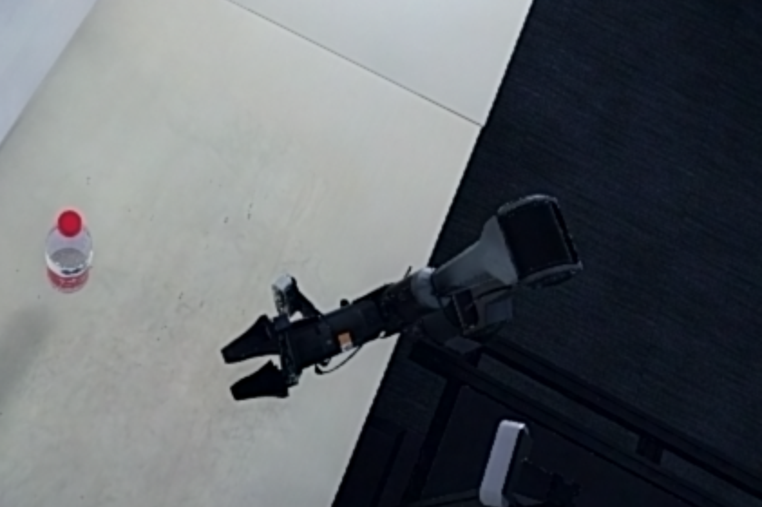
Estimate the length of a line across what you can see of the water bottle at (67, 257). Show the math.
Physical span ≈ 6.0 cm
Edges: (45, 257), (90, 257)
Apparent span = 90 - 45 = 45 px
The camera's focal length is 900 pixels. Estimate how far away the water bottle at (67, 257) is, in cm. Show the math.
Depth = focal length × physical span / apparent span = 900 × 6.0 / 45 = 120.0 cm
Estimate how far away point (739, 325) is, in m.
2.450
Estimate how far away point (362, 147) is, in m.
1.547
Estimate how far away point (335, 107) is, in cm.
156.5
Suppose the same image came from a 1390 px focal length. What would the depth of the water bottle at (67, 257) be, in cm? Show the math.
Depth = focal length × physical span / apparent span = 1390 × 6.0 / 45 = 185.3 cm
